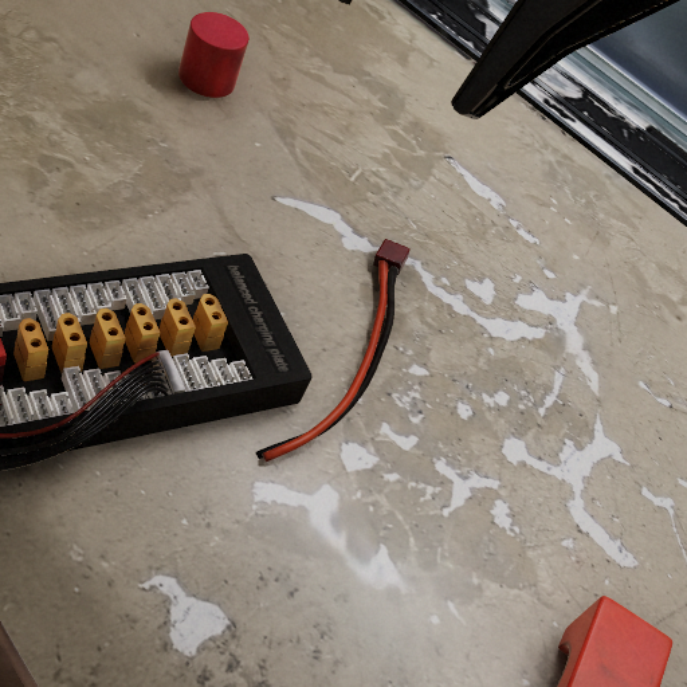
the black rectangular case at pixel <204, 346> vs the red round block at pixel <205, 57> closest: The black rectangular case
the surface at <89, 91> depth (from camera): 0.498 metres
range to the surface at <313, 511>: 0.390 metres
